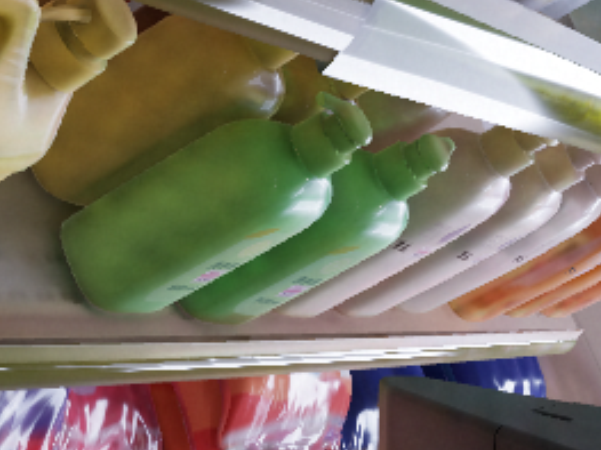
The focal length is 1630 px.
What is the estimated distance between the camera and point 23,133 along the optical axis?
63.1 cm

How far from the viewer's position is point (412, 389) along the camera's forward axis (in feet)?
0.45

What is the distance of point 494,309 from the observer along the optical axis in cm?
146.8

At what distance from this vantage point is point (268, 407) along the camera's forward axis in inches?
59.00

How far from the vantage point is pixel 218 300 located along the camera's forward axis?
1036mm

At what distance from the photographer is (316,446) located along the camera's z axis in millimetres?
1604

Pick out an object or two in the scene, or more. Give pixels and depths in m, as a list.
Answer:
- green bottle (170,220): 0.920 m

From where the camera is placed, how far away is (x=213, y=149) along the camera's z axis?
0.91 meters
